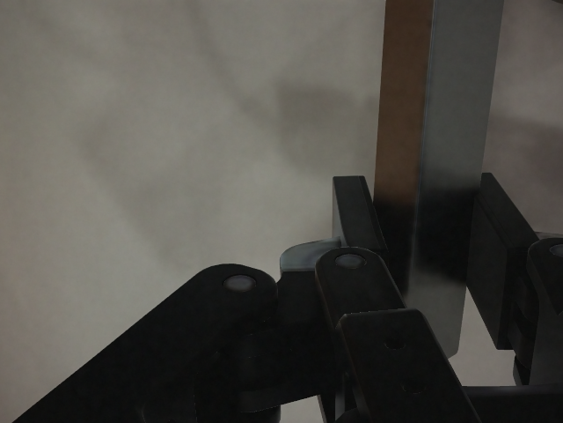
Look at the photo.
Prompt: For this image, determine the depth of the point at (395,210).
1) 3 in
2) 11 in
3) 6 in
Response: 3) 6 in

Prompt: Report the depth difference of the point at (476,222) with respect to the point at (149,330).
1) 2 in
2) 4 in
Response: 1) 2 in

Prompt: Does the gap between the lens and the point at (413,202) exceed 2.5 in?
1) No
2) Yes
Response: 2) Yes

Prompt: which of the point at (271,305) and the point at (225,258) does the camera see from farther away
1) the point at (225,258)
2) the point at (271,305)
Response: 1) the point at (225,258)

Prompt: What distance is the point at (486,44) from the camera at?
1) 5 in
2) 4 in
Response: 1) 5 in

